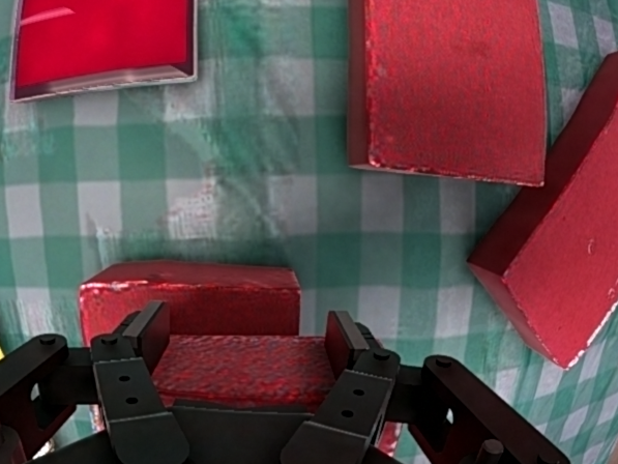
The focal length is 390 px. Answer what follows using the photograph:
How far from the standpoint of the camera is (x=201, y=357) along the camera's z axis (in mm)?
137

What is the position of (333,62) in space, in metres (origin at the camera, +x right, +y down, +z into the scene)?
(0.017, -0.102, 0.219)

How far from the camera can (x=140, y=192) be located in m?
0.215

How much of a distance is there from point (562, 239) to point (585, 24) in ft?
0.644

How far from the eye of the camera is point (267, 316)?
188 millimetres

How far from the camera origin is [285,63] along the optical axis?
21.5cm

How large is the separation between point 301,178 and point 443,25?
120mm

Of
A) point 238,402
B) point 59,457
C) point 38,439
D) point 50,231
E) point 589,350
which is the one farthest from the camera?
point 589,350

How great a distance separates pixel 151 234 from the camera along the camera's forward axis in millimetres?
220

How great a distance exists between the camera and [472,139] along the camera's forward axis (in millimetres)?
189

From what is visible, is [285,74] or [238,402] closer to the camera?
[238,402]

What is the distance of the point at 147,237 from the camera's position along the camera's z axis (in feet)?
0.721

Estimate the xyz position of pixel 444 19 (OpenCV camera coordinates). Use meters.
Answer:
(0.076, -0.111, 0.177)

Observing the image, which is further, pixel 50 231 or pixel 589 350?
pixel 589 350

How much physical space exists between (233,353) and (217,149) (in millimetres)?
124

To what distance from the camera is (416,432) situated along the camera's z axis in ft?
0.339

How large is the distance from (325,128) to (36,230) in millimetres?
198

